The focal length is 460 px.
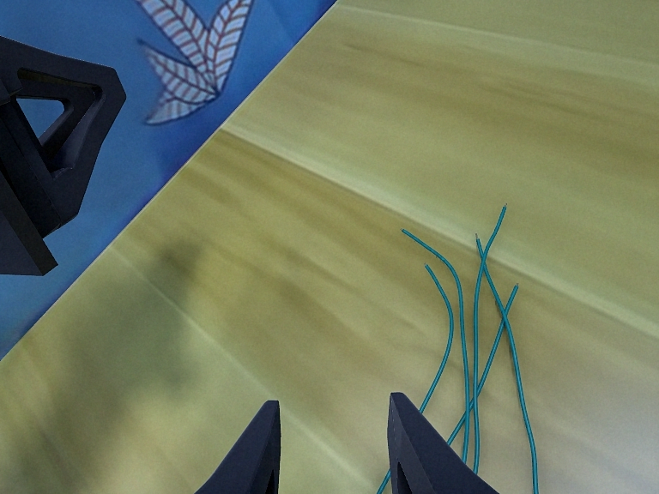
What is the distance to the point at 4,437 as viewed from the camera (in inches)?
12.94

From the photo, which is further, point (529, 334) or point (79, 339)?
point (79, 339)

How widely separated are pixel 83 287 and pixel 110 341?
0.218ft

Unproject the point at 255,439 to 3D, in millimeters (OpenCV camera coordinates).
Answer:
(-14, 37, 89)

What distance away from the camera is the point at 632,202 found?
0.850 feet

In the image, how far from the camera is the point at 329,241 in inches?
12.49

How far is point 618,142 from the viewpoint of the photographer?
0.920 feet

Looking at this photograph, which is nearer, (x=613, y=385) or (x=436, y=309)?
(x=613, y=385)

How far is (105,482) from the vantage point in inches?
11.19

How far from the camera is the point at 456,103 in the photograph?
0.340 metres

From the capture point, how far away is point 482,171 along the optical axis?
303 mm

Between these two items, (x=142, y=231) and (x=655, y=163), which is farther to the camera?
(x=142, y=231)

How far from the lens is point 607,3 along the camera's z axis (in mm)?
338

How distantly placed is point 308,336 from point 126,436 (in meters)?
0.133

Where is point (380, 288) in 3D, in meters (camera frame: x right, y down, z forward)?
(0.031, 0.026, 0.286)

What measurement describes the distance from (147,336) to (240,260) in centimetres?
8.5

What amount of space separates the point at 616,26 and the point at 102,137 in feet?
1.118
